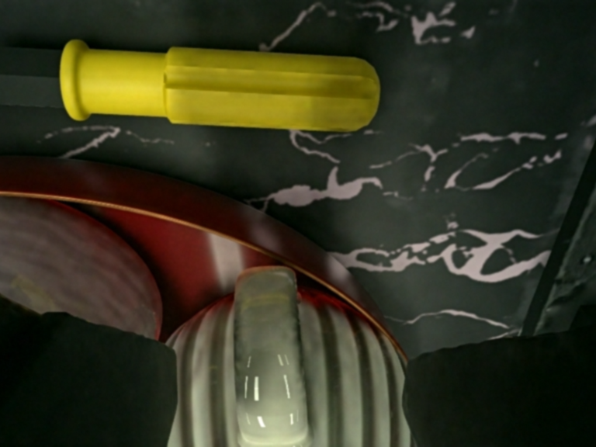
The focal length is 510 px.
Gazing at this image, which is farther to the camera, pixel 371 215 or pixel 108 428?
pixel 371 215

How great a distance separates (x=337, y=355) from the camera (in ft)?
0.508

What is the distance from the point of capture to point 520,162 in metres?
0.169

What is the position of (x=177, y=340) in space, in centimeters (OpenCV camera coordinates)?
(-4.1, 3.9, 16.9)

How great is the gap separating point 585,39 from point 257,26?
0.088 m

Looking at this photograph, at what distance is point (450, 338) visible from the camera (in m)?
0.231

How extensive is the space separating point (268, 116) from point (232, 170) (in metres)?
0.037

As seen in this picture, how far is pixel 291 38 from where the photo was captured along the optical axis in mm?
136

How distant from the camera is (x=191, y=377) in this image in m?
0.153

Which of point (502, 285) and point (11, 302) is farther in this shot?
point (502, 285)

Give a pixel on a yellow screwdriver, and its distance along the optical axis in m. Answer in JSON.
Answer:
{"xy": [121, 81], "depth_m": 0.123}

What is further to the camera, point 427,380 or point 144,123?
point 144,123

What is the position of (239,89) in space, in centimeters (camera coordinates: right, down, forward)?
(-1.5, -3.3, 12.6)

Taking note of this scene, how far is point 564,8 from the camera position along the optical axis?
137 mm

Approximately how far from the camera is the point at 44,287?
135mm

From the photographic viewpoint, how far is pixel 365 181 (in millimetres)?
170

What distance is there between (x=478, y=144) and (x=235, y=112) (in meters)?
0.080

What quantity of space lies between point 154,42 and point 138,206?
44 mm
